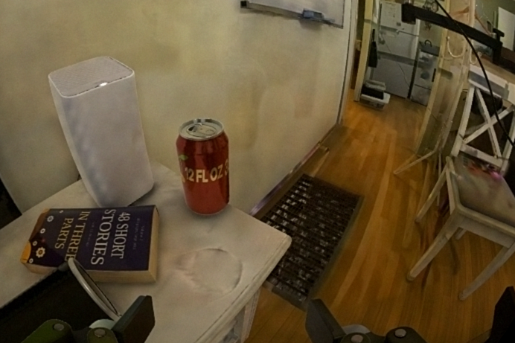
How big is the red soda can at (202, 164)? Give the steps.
Physical size ≈ 12.9 cm
Endpoints: (200, 118), (205, 215)
Size in the image = √((205 − 200)² + (215 − 118)²) = 97 px
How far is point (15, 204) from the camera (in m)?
0.203
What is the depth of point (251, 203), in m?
1.129
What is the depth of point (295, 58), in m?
0.993
